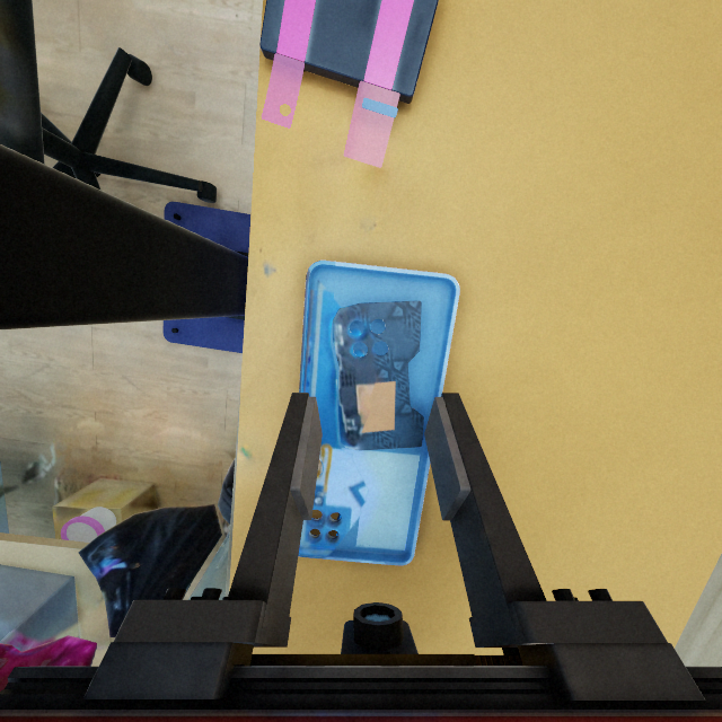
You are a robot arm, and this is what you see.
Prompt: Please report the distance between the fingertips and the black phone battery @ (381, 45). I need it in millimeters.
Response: 151 mm

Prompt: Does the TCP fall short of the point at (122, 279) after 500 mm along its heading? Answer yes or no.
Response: no

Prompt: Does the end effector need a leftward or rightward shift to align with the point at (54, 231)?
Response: left

